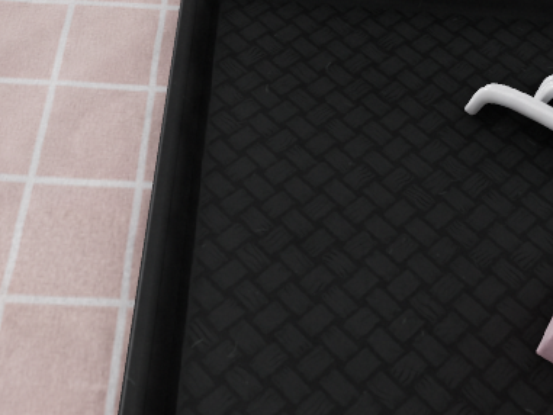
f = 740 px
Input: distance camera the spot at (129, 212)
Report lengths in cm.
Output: 25.9 centimeters
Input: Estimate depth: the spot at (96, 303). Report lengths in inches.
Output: 9.4 inches
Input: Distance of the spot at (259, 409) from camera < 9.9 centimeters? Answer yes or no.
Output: no
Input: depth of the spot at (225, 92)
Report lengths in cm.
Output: 28.9 centimeters
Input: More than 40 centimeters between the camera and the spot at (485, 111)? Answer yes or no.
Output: no
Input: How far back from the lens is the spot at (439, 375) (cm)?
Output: 23.0 centimeters
